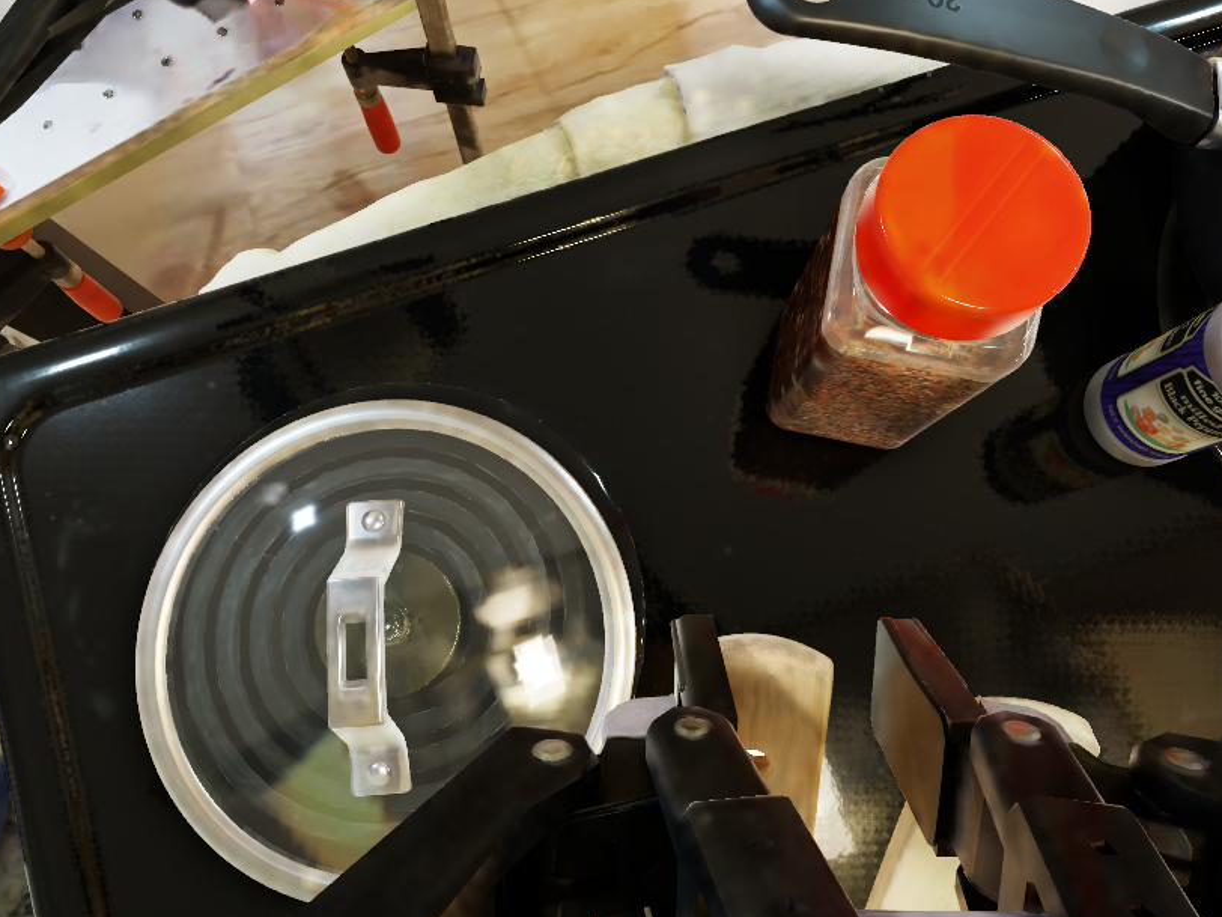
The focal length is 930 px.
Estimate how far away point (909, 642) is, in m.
0.155
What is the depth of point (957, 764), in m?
0.131
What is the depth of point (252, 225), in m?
1.348
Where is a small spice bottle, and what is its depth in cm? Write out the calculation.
Pixel: (1174, 419)
Edge pixels: (1161, 336), (1217, 444)
Size in pixels = √((1217 − 1161)² + (444 − 336)²) = 122 px
Physical size ≈ 4.2 cm
Depth = focal length × physical size / size in pixels = 930 × 4.2 / 122 = 32.0 cm
